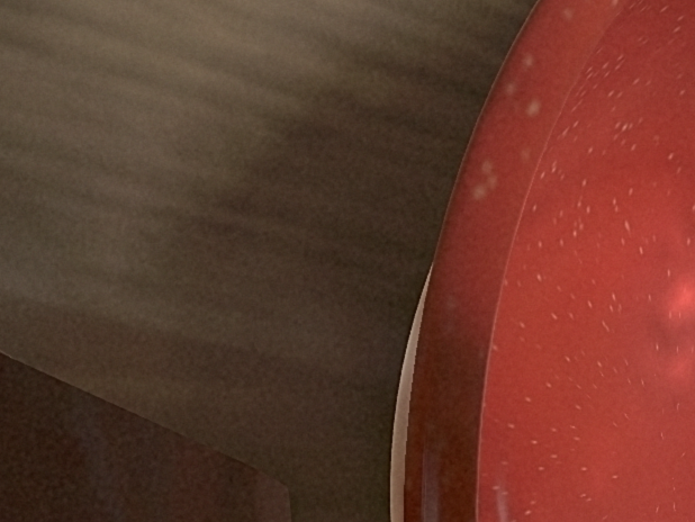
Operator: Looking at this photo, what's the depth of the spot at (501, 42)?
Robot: The depth is 18.0 cm.
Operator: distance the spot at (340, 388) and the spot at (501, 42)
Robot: That's roughly 5.7 cm.
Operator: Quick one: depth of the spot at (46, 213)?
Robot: 14.4 cm, roughly.
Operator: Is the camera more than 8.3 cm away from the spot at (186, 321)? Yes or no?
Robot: yes
